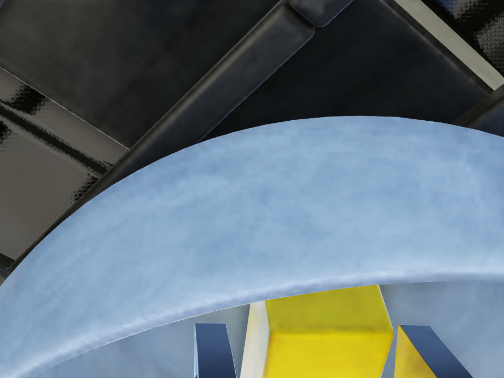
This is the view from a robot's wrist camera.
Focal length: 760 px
Aiming the end effector at the spot at 125,58 requires, in the camera image, a move up.
The along-axis distance from the fingertips to the spot at 476,85 works out to 4 centimeters.
Seen from the wrist camera, the spot at 125,58 is offset from the fingertips by 4 centimeters to the left.
